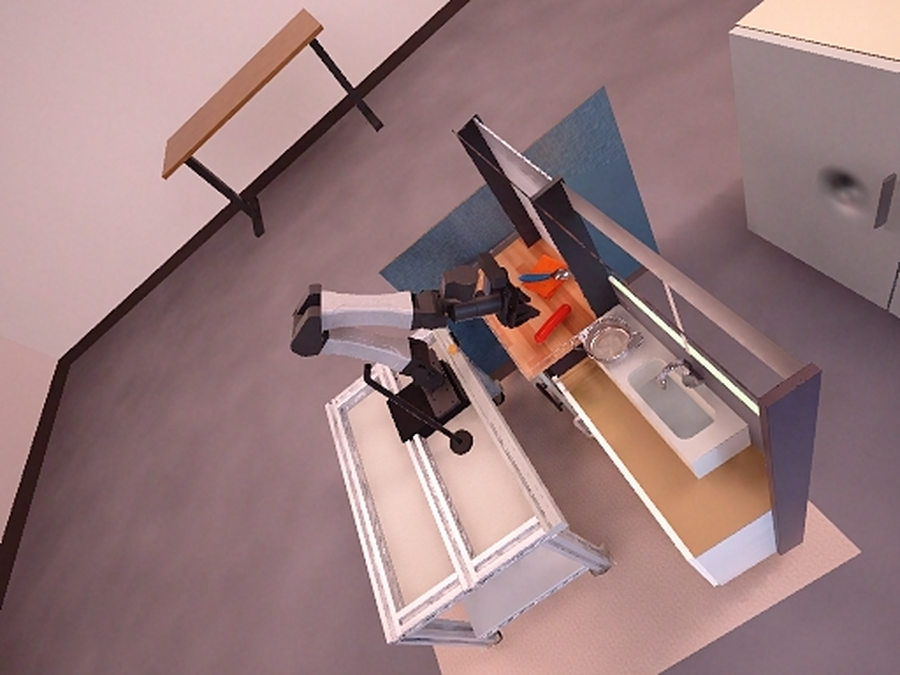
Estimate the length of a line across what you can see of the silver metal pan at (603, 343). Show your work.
True size ≈ 9.9 cm
Edges: (588, 355), (629, 326)
Apparent size = sqrt((629 - 588)^2 + (355 - 326)^2) = 50 px
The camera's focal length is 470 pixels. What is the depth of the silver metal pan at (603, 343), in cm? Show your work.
Distance = focal length * true size / apparent size = 470 * 9.9 / 50 = 93.1 cm
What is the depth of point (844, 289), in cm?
129.2
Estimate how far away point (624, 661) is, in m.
1.14
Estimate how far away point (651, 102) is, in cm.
204.3
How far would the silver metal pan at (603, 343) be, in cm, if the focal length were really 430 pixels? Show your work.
Distance = focal length * true size / apparent size = 430 * 9.9 / 50 = 85.1 cm
